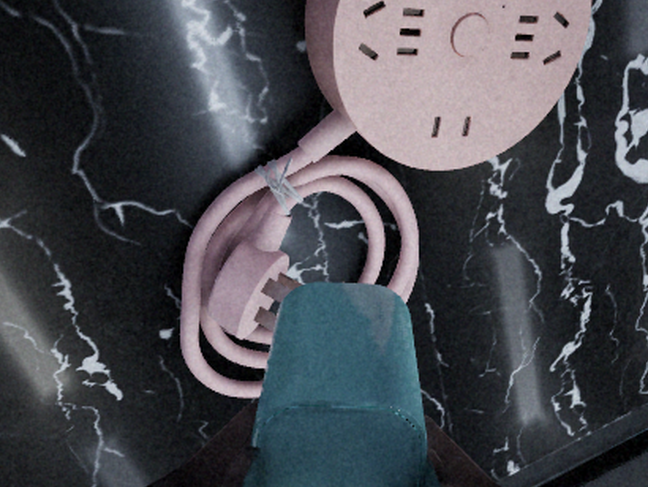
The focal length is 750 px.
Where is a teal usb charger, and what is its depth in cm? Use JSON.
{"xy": [326, 356], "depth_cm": 12.4}
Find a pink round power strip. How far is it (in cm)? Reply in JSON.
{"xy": [433, 70], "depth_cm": 25.9}
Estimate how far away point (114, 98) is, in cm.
25.1
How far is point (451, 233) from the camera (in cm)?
33.8
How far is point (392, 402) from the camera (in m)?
0.11
